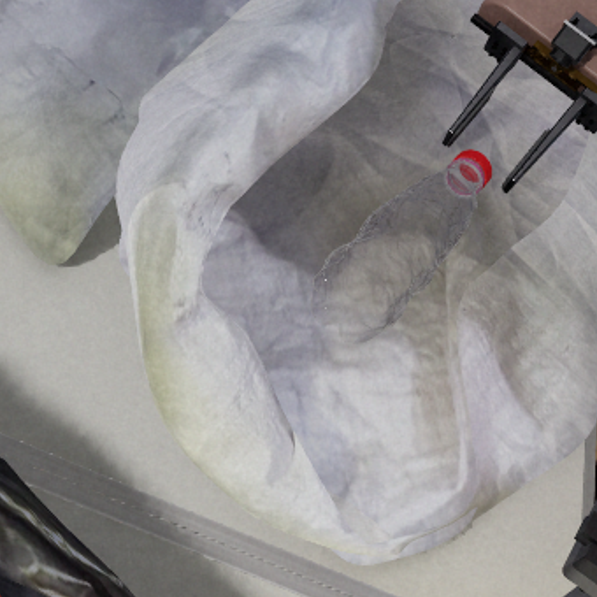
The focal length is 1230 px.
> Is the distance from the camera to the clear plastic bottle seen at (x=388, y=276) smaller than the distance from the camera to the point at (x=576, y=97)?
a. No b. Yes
b
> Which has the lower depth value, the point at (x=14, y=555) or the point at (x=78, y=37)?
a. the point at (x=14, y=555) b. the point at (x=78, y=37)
a
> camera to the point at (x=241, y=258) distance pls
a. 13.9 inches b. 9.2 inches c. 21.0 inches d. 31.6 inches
d
